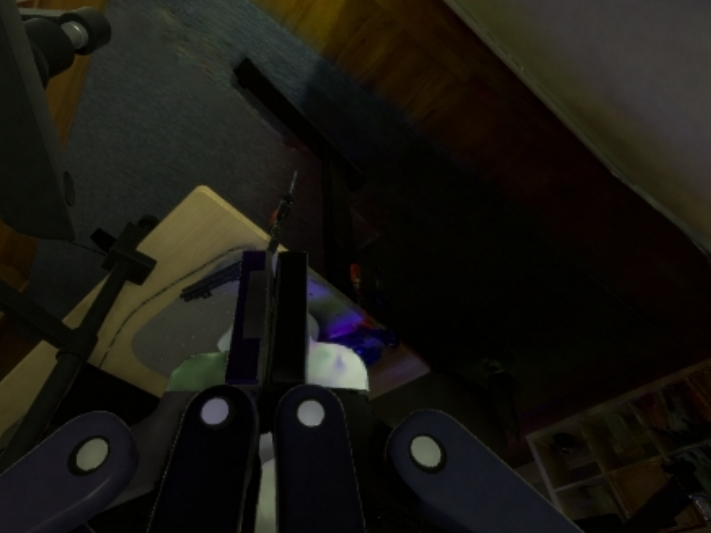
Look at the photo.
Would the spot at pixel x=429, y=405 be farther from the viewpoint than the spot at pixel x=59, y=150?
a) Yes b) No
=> a
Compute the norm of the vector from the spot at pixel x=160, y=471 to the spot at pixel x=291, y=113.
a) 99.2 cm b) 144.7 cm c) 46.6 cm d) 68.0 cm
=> b
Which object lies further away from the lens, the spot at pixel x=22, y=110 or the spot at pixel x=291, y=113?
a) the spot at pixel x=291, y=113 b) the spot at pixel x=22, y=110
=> a
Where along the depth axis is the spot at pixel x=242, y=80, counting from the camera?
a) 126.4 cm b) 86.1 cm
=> a
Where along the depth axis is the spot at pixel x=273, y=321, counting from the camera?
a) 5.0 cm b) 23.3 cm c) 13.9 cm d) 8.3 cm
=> d
